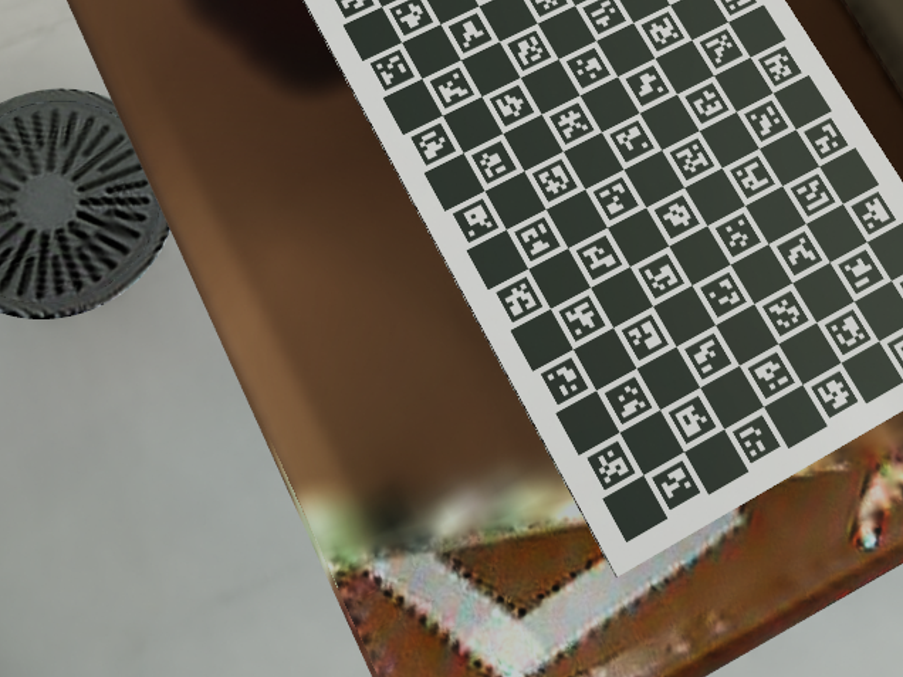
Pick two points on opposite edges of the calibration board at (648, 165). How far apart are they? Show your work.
Physical span ≈ 20.0 cm
Opposite edges: (454, 279), (824, 63)
Span in the image = √((824 − 454)² + (279 − 63)²) = 428 px
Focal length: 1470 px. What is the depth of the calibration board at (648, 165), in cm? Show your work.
Depth = focal length × physical span / span in the image = 1470 × 20.0 / 428 = 68.7 cm
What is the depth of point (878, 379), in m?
0.636
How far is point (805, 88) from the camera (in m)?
0.679
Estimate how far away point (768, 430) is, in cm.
62.5
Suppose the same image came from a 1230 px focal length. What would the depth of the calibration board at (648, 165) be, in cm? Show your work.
Depth = focal length × physical span / span in the image = 1230 × 20.0 / 428 = 57.5 cm
